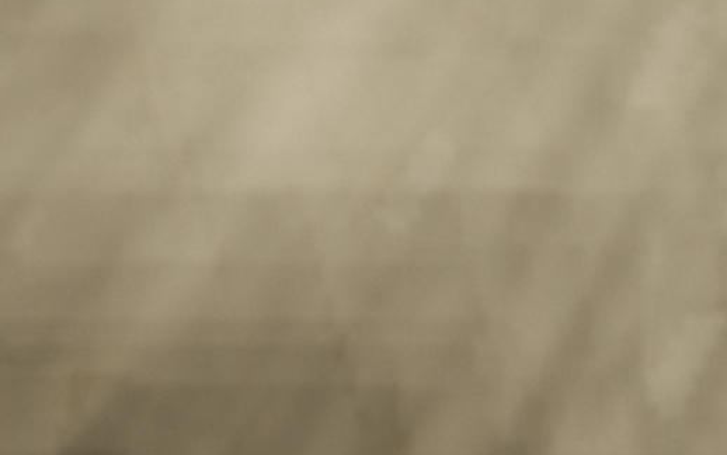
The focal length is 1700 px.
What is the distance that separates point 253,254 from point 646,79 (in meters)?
0.018

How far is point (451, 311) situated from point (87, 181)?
16mm

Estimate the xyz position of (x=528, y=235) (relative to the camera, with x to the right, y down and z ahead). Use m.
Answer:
(0.007, 0.000, 0.071)

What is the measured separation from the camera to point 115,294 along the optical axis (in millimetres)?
71

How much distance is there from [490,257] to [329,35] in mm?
12

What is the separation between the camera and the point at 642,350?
70mm

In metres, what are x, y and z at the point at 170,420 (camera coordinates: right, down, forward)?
(-0.008, 0.008, 0.070)

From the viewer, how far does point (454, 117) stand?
2.85 inches

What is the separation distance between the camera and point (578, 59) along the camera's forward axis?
7.3cm

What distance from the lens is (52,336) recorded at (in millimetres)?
71

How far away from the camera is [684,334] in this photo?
0.229 ft

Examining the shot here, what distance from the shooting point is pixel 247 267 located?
71 millimetres

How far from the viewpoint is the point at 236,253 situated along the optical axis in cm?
7.1

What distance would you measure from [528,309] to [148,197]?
0.66 inches

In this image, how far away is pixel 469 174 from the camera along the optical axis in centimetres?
7.2

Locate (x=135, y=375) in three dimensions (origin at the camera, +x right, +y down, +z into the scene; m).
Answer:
(-0.009, 0.006, 0.070)
